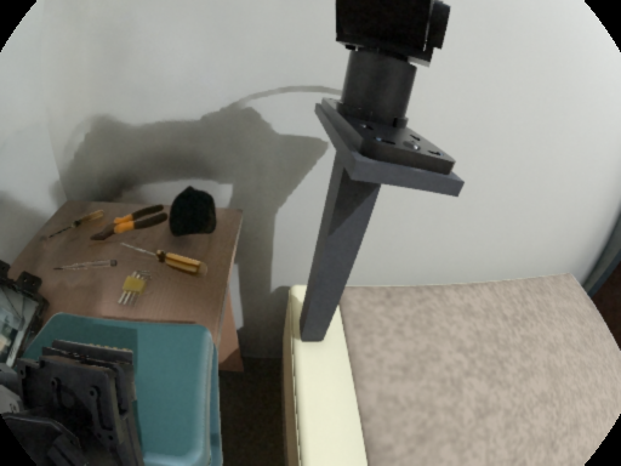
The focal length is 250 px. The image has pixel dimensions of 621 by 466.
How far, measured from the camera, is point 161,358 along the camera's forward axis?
16.0 cm

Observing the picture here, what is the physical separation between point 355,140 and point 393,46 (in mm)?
100

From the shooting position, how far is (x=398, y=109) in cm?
18.2

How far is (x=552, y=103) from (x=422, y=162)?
607mm

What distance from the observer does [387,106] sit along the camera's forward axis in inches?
6.97

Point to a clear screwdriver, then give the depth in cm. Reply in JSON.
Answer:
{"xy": [93, 263], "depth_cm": 25.6}

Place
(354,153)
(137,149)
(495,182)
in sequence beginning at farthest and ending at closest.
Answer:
(495,182), (137,149), (354,153)

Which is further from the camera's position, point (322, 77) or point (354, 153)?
point (322, 77)

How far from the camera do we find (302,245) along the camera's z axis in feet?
1.74

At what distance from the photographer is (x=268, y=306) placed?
658 millimetres

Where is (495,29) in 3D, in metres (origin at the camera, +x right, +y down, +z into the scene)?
(0.340, -0.374, 0.251)

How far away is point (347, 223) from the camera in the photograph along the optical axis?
0.858ft

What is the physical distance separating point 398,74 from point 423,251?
1.644 feet

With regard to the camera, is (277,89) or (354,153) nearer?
(354,153)

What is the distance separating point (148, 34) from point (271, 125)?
26.8 centimetres

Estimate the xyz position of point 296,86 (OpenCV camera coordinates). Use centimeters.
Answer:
(-2.1, -22.2, 33.1)

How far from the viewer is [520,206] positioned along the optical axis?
516mm

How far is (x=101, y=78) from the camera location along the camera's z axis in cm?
25.8
